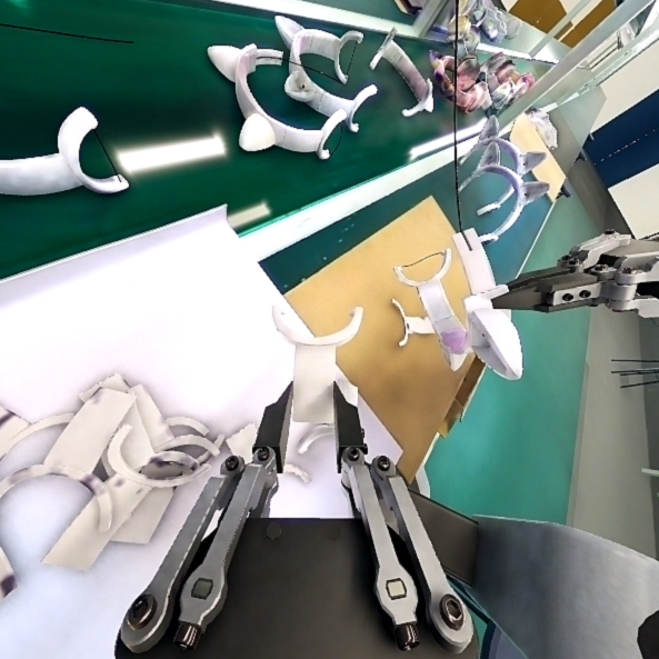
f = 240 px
> Estimate how far from the lens the white curved-end strip at (x=136, y=445) is. I need it in m. Answer in a sentence.
The range from the camera to the white curved-end strip at (x=136, y=445) is 0.171m.
> Estimate depth: the cat ear headband at (x=251, y=133). I need it in m. Answer in a sentence.
The image puts the cat ear headband at (x=251, y=133) at a depth of 0.312m.
> which is nearer, the point at (x=629, y=599) or the point at (x=330, y=549)
Answer in a sentence.
Comparing how far the point at (x=629, y=599) and the point at (x=330, y=549) are from the camera, the nearer is the point at (x=330, y=549).
> Depth to the point at (x=38, y=247), please. I need it in m. Answer in a sentence.
The point at (x=38, y=247) appears at a camera distance of 0.196m.
> Tell me by how much the point at (x=339, y=232) is farther from the camera than the point at (x=96, y=257). I need it in m. Answer in a sentence.
The depth of the point at (x=339, y=232) exceeds that of the point at (x=96, y=257) by 0.178m.
